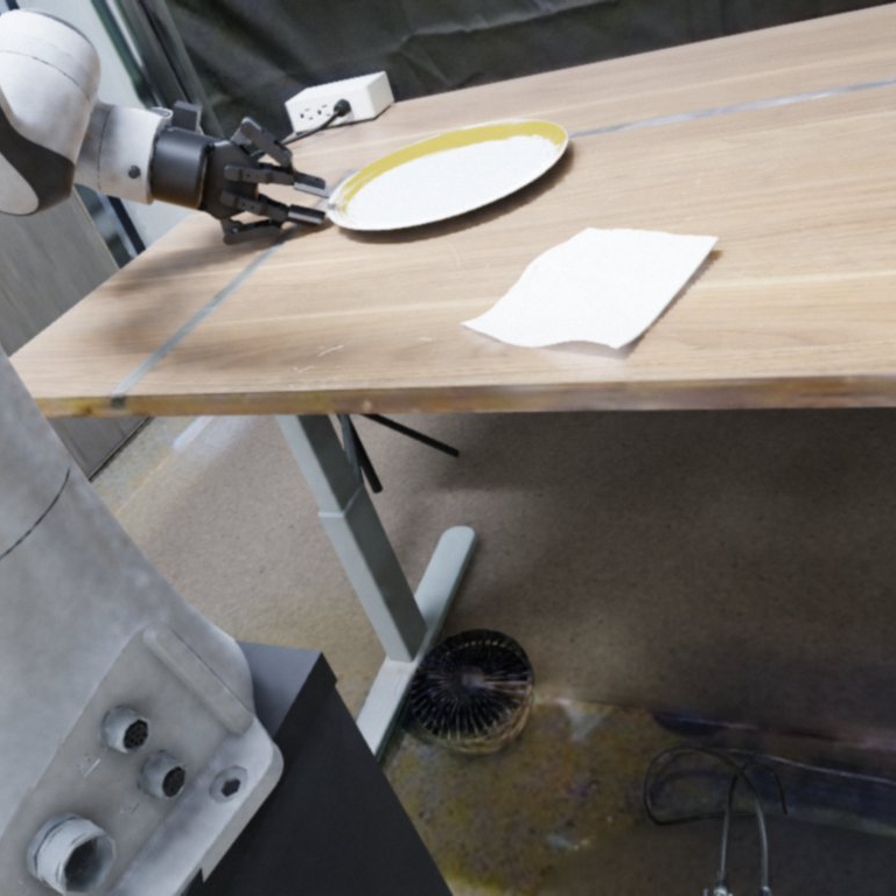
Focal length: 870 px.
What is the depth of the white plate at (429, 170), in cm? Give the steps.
Actual span: about 26.2 cm
Edges: (328, 214), (567, 135)
Span in the image = sqrt((567 - 328)^2 + (214 - 135)^2) = 252 px
Depth = focal length * actual span / span in the image = 870 * 26.2 / 252 = 90.5 cm
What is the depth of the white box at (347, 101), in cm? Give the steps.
Actual span: about 15.4 cm
Edges: (289, 118), (390, 90)
Span in the image = sqrt((390 - 289)^2 + (118 - 90)^2) = 105 px
Depth = focal length * actual span / span in the image = 870 * 15.4 / 105 = 127.6 cm
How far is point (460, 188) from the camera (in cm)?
90.1
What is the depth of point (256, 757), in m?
0.363
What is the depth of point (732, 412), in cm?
188.6
